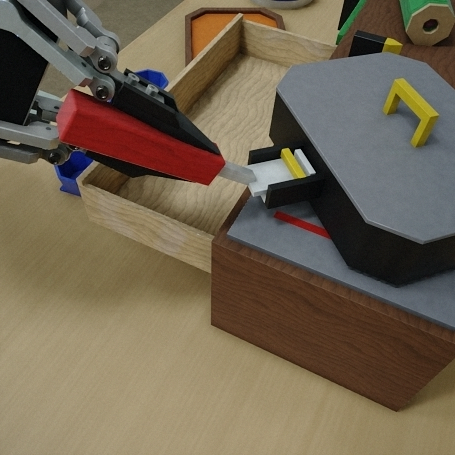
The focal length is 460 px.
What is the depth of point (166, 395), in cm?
32.9
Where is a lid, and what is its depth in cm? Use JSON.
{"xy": [352, 108], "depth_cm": 28.4}
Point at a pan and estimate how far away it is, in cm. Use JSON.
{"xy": [398, 253], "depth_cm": 23.4}
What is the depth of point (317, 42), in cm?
44.4
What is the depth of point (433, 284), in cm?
25.8
